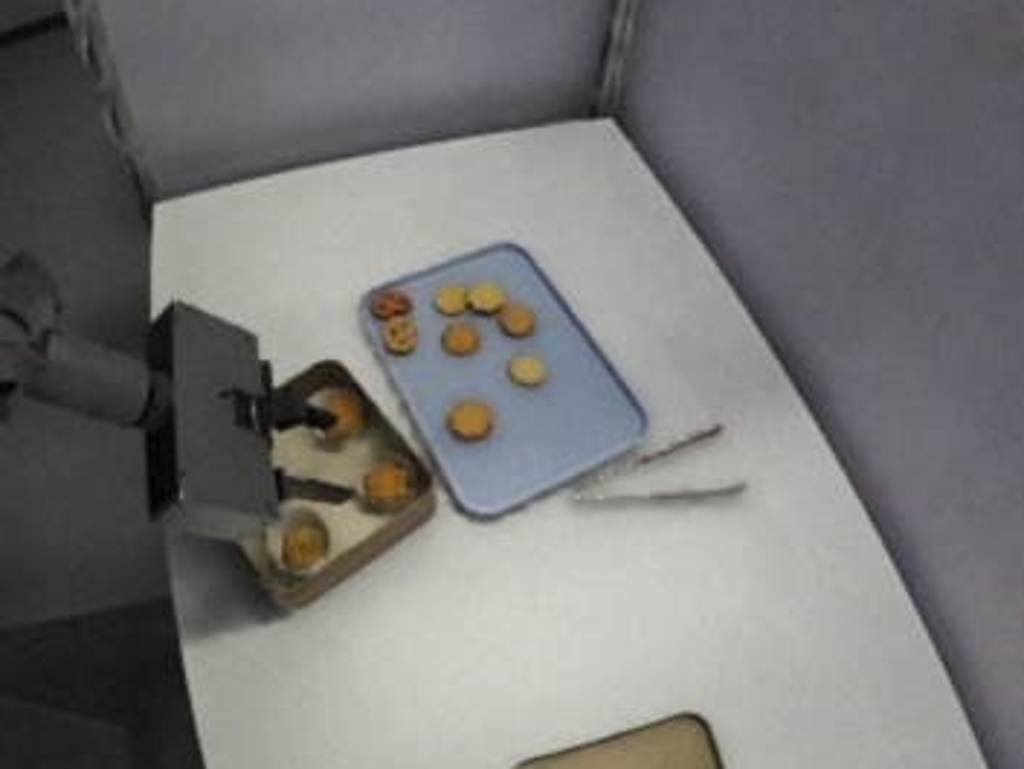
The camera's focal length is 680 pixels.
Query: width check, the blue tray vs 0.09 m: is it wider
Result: Yes
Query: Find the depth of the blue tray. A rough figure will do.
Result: 0.69 m
